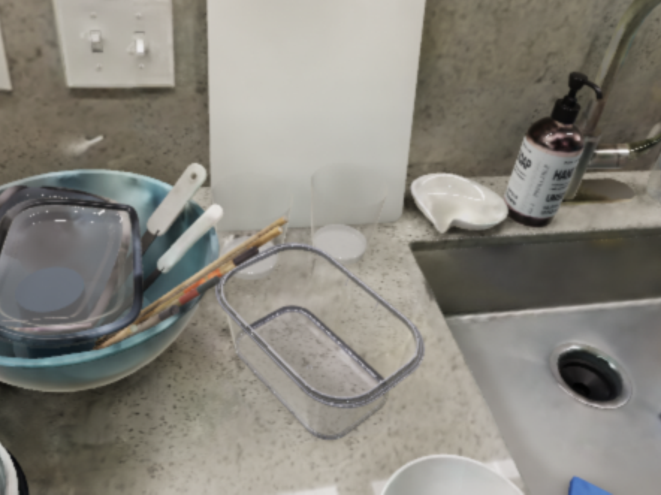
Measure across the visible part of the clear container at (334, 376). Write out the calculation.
Real span ≈ 13.7 cm
Edge pixels: (260, 380), (364, 282)
Span in pixels = √((364 - 260)² + (380 - 282)²) = 143 px
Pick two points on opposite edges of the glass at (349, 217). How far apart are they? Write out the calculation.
Real span ≈ 12.3 cm
Edge pixels: (349, 163), (349, 264)
Span in pixels = 264 - 163 = 101 px
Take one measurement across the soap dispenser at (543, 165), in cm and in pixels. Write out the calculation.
Real span ≈ 21.4 cm
Edge pixels: (520, 224), (582, 73)
Span in pixels = √((582 - 520)² + (224 - 73)²) = 163 px
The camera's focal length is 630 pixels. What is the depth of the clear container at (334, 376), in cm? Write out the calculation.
Depth = focal length · real span / span in pixels = 630 · 13.7 / 143 = 60.4 cm
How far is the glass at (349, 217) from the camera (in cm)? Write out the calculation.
Depth = focal length · real span / span in pixels = 630 · 12.3 / 101 = 76.7 cm
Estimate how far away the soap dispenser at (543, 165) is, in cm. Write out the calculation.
Depth = focal length · real span / span in pixels = 630 · 21.4 / 163 = 82.7 cm
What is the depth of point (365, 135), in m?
0.779
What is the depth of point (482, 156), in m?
0.934
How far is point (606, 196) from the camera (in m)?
0.941
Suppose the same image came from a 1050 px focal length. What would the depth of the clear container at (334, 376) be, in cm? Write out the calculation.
Depth = focal length · real span / span in pixels = 1050 · 13.7 / 143 = 100.6 cm
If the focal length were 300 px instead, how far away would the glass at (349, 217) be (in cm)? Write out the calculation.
Depth = focal length · real span / span in pixels = 300 · 12.3 / 101 = 36.5 cm
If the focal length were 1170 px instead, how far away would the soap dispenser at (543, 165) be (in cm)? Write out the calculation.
Depth = focal length · real span / span in pixels = 1170 · 21.4 / 163 = 153.6 cm
